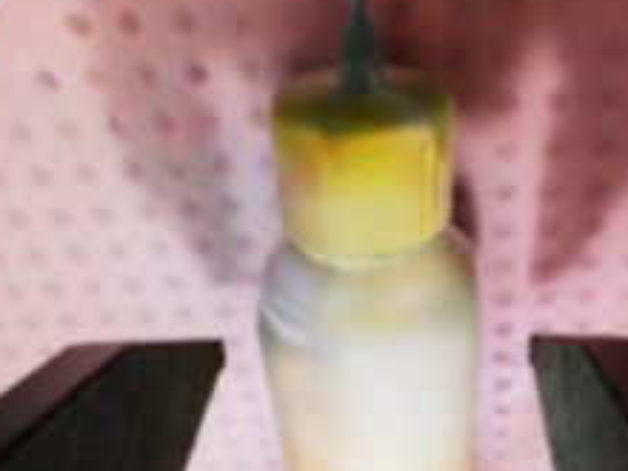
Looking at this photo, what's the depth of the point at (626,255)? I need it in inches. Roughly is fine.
About 4 inches from the camera.
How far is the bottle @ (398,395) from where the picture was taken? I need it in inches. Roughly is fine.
Around 3 inches.
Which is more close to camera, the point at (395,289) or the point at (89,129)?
It looks like the point at (395,289) is nearer.
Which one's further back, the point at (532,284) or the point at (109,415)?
That's the point at (532,284).
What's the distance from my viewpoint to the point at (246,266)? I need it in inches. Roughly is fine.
It's roughly 4 inches from the lens.
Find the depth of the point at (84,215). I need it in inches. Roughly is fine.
4 inches, roughly.
